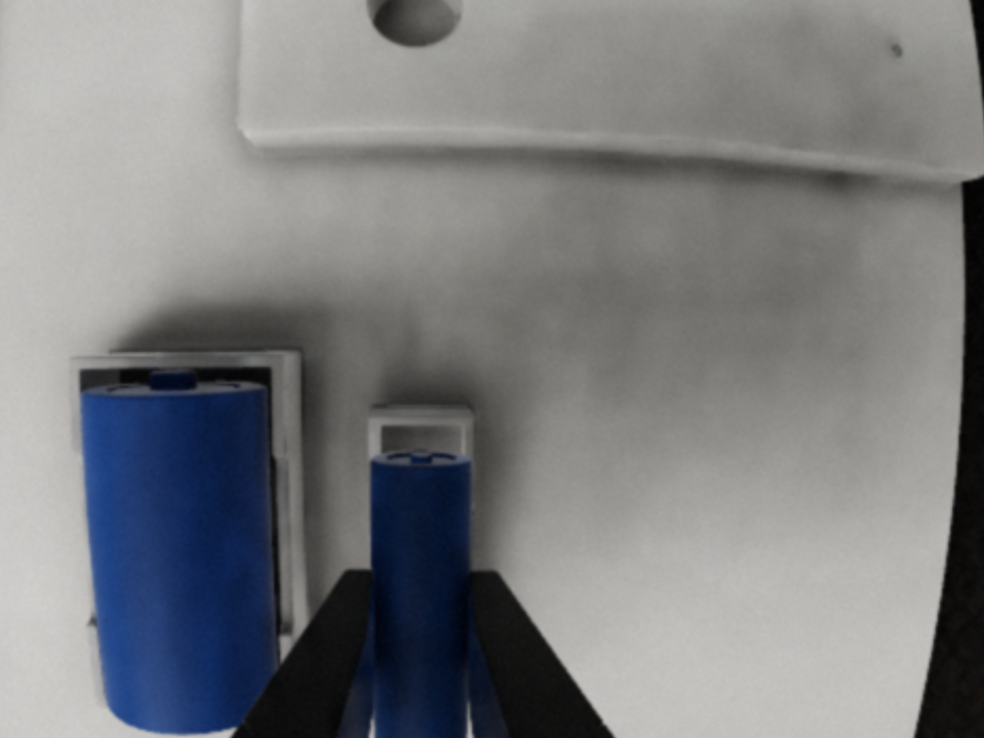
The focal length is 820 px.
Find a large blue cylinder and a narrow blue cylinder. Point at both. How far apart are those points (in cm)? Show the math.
Large blue cylinder: at (165, 654), depth ≈ 12.5 cm
Narrow blue cylinder: at (418, 646), depth ≈ 11.2 cm
Gap across the image ≈ 4.2 cm
Depth gap = 12.5 - 11.2 = 1.3 cm
Distance = √(gap across the image² + depth gap²) = √(4.2² + 1.3²) = 4.4 cm
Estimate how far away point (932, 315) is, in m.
0.151
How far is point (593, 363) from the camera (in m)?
0.153
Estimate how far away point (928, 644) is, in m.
0.159
